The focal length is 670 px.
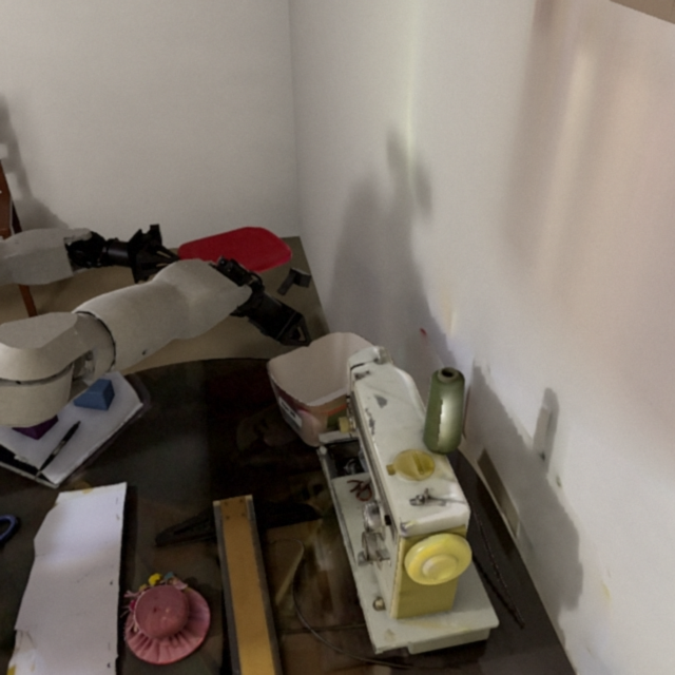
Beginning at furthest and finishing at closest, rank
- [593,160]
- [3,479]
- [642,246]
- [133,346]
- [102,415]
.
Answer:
[102,415], [3,479], [133,346], [593,160], [642,246]

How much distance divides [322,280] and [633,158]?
7.701 ft

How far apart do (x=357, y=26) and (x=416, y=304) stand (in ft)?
2.56

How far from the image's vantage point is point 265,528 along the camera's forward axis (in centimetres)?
113.1

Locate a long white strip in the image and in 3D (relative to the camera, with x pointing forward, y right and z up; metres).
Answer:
(62, 604), at (1.011, -0.412, -0.400)

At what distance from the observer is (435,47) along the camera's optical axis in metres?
1.19

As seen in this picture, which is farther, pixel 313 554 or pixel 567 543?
pixel 313 554

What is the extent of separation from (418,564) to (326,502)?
38.7 cm

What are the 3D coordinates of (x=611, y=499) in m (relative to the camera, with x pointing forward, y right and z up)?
(0.792, 0.321, -0.190)

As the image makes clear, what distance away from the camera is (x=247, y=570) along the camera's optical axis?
1.05 meters

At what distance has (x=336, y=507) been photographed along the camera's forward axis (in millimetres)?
1082

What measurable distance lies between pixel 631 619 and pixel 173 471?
2.588 feet

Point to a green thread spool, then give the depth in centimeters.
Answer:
(448, 416), 84.5 centimeters

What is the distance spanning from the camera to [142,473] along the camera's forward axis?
1.23 meters

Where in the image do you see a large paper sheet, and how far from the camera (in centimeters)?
(89,434), 129.8 centimeters

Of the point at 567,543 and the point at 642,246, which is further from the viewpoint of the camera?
the point at 567,543

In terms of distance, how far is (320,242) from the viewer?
290.7 cm

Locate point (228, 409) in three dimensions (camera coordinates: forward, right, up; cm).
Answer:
(136.9, -22.1, -14.7)

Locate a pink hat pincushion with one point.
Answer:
(168,627)

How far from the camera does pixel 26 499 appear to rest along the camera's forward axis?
3.889ft

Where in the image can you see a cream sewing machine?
(426, 604)

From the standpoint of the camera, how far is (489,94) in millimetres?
988
